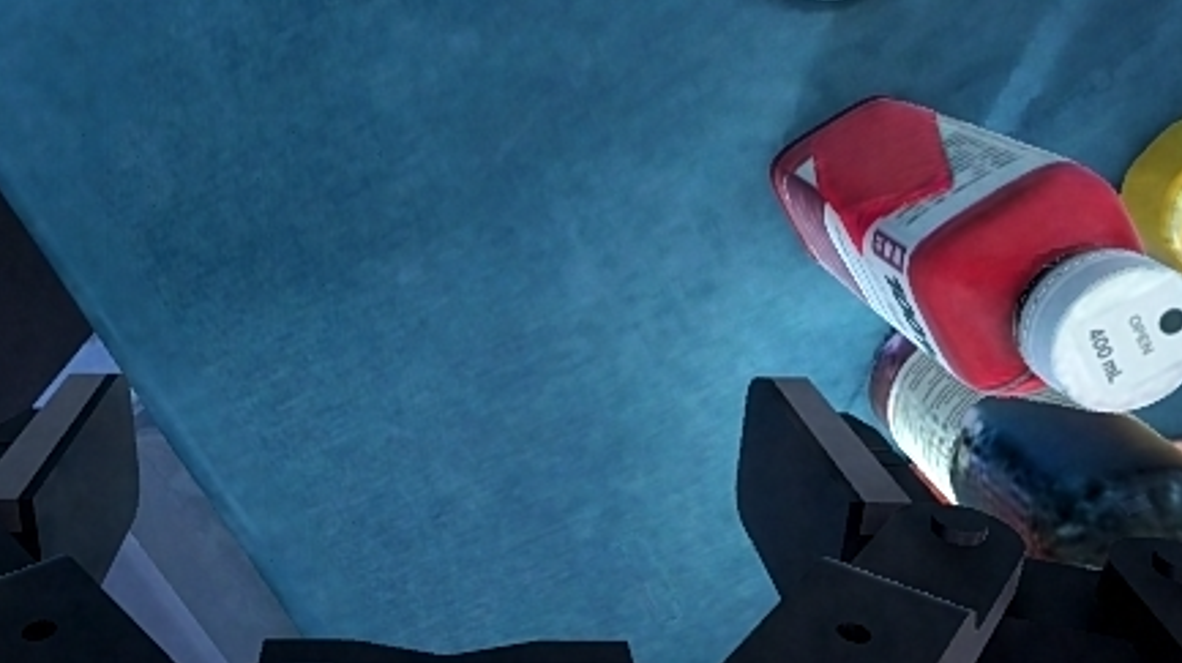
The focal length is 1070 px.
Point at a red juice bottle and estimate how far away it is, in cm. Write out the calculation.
Location: (869, 189)
Opposite edges: (878, 313), (1018, 142)
Apparent size = √((1018 − 878)² + (313 − 142)²) = 221 px
Real size ≈ 7.2 cm
Distance from the camera = focal length × real size / apparent size = 1070 × 7.2 / 221 = 34.9 cm
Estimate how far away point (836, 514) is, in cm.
11.6
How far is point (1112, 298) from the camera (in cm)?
26.7
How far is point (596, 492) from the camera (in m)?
0.49
